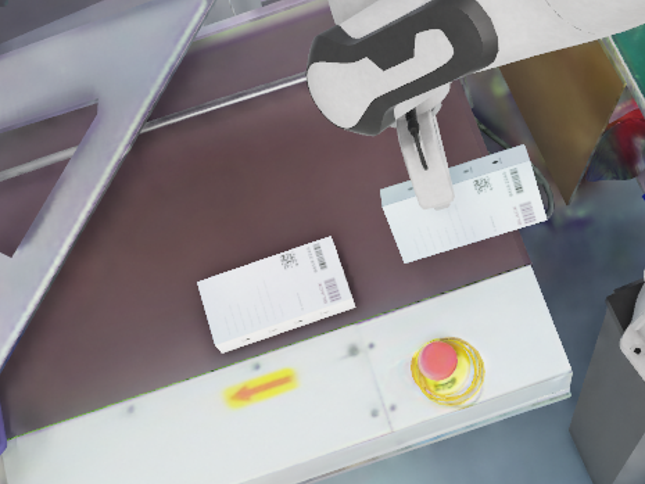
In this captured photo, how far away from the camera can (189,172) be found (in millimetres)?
1432

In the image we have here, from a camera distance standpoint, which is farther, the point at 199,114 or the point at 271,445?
the point at 199,114

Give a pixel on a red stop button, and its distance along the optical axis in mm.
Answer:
(436, 359), 1274 mm

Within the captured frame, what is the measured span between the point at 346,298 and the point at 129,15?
44.9 cm

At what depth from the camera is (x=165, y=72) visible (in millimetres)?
1414

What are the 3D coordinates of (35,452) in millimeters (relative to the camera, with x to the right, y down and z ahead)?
(-324, 238, 1336)

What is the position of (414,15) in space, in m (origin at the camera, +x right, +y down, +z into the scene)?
(0.069, -0.169, 0.886)

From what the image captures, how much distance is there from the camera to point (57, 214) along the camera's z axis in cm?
136.8

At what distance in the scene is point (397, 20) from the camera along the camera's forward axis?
915mm

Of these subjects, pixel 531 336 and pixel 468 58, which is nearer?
pixel 468 58

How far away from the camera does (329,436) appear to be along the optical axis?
1.29 m

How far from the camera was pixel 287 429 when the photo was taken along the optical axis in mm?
1302

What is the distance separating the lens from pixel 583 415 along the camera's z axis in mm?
1906

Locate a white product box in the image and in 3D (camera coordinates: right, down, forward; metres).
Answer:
[501, 183], at (0.187, -0.061, 1.228)

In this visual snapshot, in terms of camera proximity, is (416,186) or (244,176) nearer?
(416,186)

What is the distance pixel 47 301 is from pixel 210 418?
0.25 meters

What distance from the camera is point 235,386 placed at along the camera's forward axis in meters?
1.33

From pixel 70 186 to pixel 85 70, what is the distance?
15.2cm

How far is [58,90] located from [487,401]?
2.055 feet
